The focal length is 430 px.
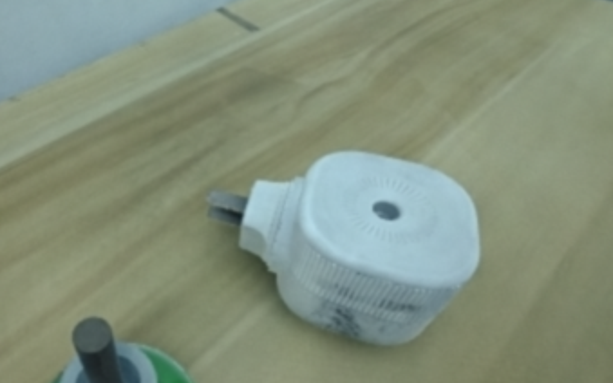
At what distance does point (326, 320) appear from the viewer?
0.157 m

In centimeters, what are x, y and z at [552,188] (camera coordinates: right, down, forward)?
(10.3, 0.1, 25.4)

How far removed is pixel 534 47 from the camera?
0.366 m

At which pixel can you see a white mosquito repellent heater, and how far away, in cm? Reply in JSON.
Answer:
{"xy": [367, 248], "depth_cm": 14.0}

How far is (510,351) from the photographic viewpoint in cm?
17.9

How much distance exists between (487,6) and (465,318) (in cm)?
30.1

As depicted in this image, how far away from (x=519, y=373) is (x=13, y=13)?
28.6 centimetres

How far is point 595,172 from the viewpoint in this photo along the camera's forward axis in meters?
0.270

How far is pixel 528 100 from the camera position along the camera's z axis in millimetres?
313

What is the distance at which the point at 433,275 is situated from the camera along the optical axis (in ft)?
0.455

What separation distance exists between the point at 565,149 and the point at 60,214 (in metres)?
0.257

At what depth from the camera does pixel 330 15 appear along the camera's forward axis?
0.361 meters

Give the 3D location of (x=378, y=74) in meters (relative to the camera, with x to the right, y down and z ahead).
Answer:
(0.033, -0.071, 0.307)

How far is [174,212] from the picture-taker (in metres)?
0.187
